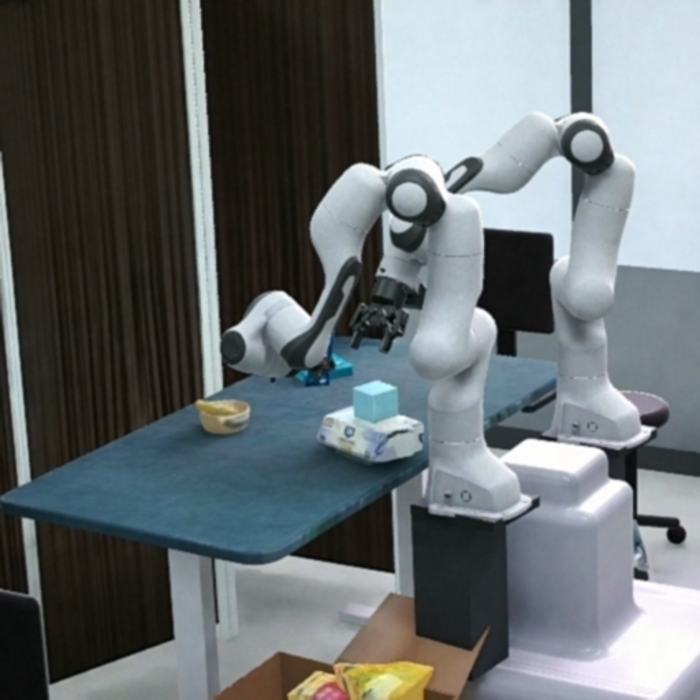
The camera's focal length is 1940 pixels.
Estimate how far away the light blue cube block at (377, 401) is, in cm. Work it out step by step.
True size ≈ 10.0 cm
Opposite edges: (352, 401), (397, 401)
Size in pixels = 397 - 352 = 45 px
Distance = focal length * true size / size in pixels = 1940 * 10.0 / 45 = 431.1 cm
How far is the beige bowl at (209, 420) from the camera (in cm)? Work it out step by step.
True size ≈ 11.3 cm
Opposite edges: (199, 416), (248, 416)
Size in pixels = 248 - 199 = 49 px
Distance = focal length * true size / size in pixels = 1940 * 11.3 / 49 = 447.4 cm
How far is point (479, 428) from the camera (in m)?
3.898
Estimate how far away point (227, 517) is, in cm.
396.8
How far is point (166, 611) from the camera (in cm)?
499.7
